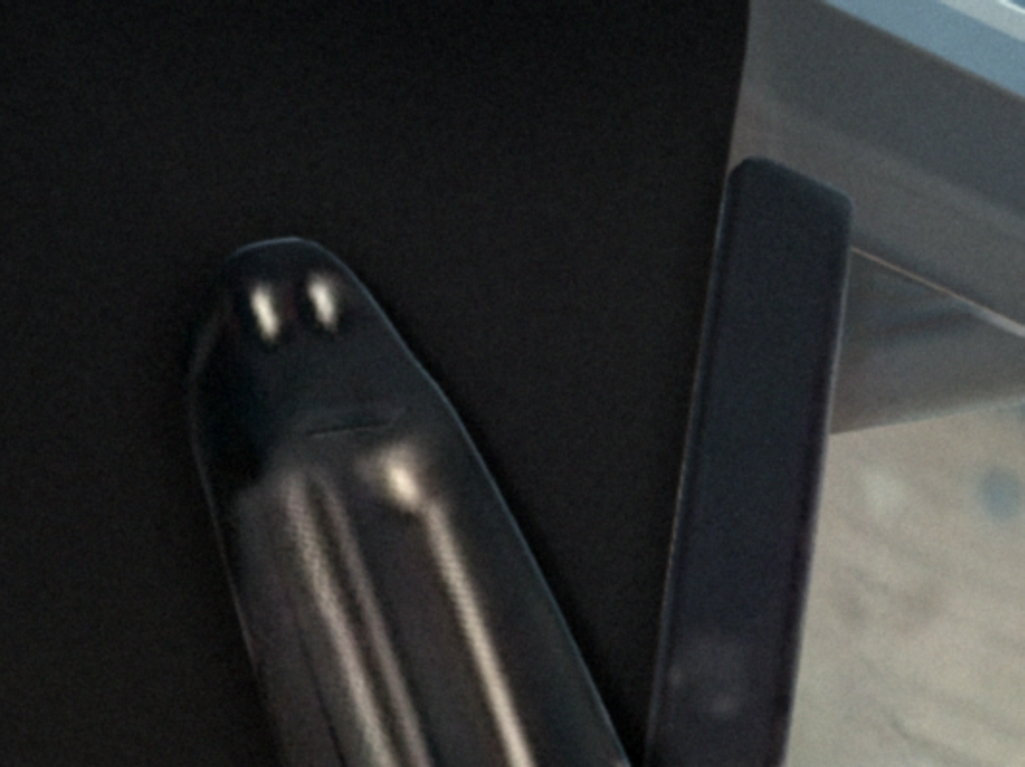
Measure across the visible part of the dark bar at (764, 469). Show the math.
Real size ≈ 1.8 cm
Edge pixels: (685, 459), (824, 478)
Size in pixels = √((824 − 685)² + (478 − 459)²) = 140 px
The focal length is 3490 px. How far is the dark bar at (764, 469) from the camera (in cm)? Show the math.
Depth = focal length × real size / size in pixels = 3490 × 1.8 / 140 = 44.9 cm
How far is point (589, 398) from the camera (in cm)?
42.4
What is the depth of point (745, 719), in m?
0.410
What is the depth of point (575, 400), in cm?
42.3
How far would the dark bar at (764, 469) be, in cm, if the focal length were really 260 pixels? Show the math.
Depth = focal length × real size / size in pixels = 260 × 1.8 / 140 = 3.3 cm
